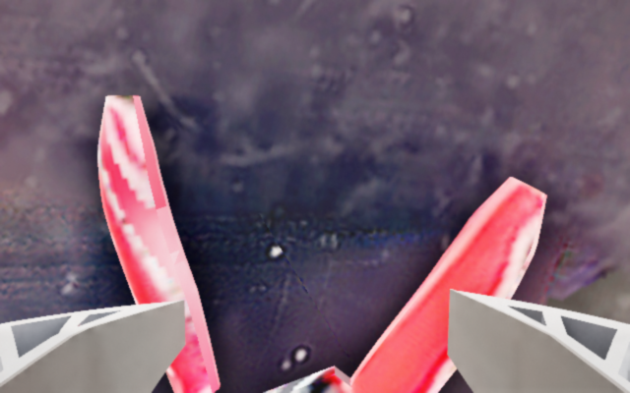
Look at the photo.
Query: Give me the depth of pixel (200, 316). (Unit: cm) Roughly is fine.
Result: 13cm
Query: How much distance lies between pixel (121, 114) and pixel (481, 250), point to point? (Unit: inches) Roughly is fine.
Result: 4in
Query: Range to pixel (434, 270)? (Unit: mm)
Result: 131mm
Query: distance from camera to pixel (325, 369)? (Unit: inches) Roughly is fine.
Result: 5in
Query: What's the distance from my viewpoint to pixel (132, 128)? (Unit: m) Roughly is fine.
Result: 0.12m
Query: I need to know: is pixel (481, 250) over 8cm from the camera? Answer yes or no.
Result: Yes
